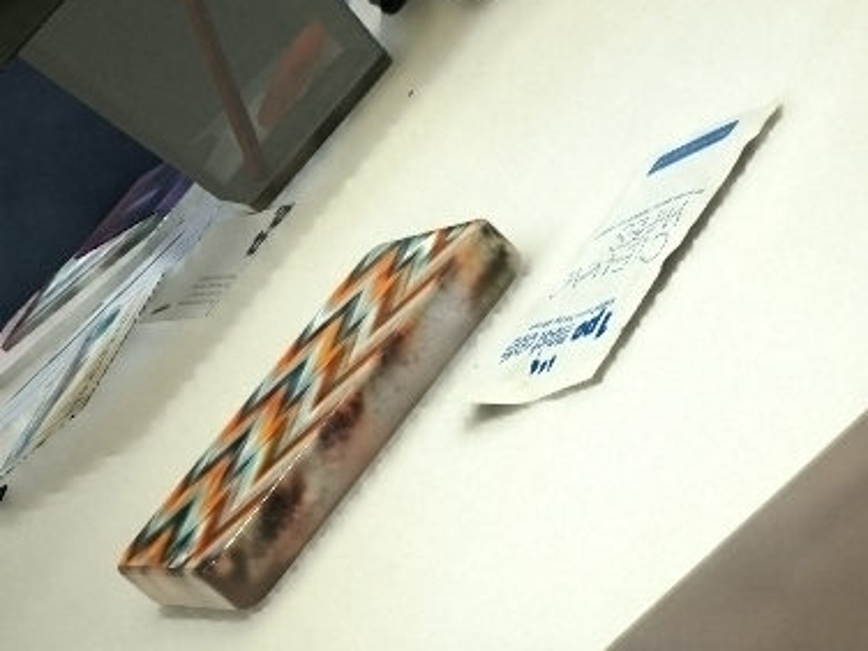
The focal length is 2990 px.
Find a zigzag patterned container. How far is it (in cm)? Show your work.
Location: (449, 287)
Edges: (170, 604), (481, 219)
Apparent size = √((481 - 170)² + (604 - 219)²) = 495 px
Actual size ≈ 11.3 cm
Distance from the camera = focal length · actual size / apparent size = 2990 · 11.3 / 495 = 68.3 cm
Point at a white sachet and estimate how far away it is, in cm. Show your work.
Location: (589, 322)
Edges: (504, 403), (748, 108)
Apparent size = √((748 - 504)² + (403 - 108)²) = 383 px
Actual size ≈ 8.1 cm
Distance from the camera = focal length · actual size / apparent size = 2990 · 8.1 / 383 = 63.2 cm
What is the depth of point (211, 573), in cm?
65.0
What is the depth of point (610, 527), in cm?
52.1
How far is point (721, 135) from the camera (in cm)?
62.9
